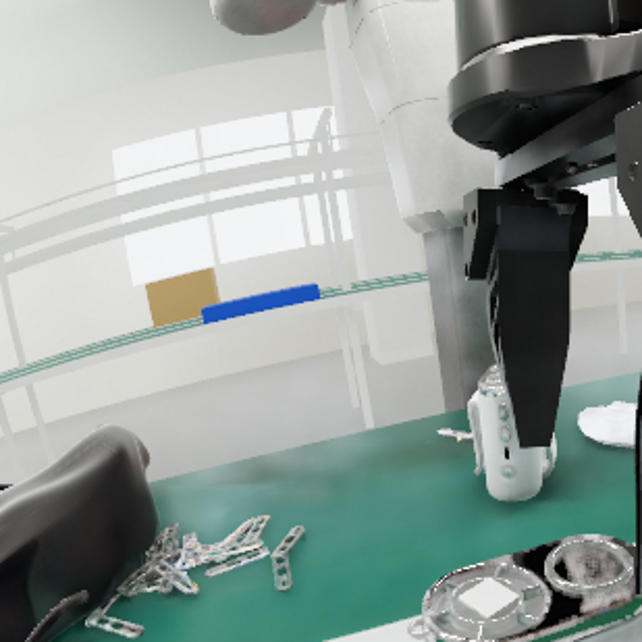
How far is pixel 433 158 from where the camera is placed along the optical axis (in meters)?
0.54

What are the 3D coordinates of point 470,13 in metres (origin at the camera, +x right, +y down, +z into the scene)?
(0.029, -0.072, 0.107)

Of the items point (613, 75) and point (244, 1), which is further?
point (244, 1)

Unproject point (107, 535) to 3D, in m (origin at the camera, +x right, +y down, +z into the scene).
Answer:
(-0.143, 0.127, 0.310)

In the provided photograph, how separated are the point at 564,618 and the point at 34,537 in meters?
0.29

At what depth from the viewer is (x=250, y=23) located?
55.1 centimetres

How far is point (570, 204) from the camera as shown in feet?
0.52

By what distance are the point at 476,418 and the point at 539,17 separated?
29.5 cm

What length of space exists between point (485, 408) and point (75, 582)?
28.0cm

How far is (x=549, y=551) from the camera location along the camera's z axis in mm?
133

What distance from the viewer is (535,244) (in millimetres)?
170

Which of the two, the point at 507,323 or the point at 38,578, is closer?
the point at 507,323

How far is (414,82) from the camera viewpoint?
1.723 ft

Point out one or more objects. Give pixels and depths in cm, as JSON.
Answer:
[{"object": "black bag", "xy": [44, 545], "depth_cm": 27.1}, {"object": "crumpled white tissue", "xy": [618, 424], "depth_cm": 38.1}]

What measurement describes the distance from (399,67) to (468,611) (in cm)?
53.5

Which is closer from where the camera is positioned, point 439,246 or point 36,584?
point 36,584

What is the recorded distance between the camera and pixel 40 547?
268 mm

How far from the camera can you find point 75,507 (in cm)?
29.6
